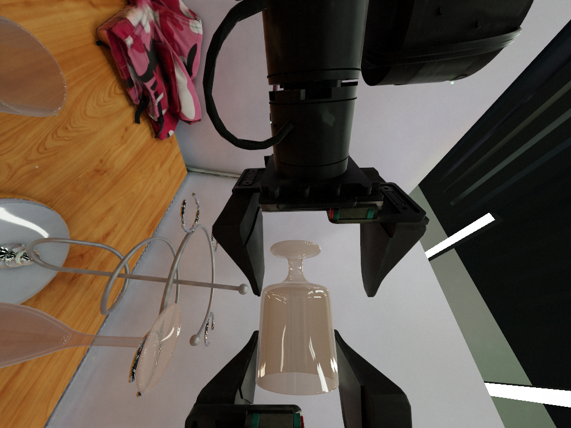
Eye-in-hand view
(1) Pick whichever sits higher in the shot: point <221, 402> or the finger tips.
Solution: the finger tips
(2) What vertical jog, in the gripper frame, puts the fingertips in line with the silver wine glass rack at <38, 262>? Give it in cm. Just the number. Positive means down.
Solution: -7.0
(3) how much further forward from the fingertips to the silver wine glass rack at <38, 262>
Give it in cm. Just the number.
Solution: 4.7
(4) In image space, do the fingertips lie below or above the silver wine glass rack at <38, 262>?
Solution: below
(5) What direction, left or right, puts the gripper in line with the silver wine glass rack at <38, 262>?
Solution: left
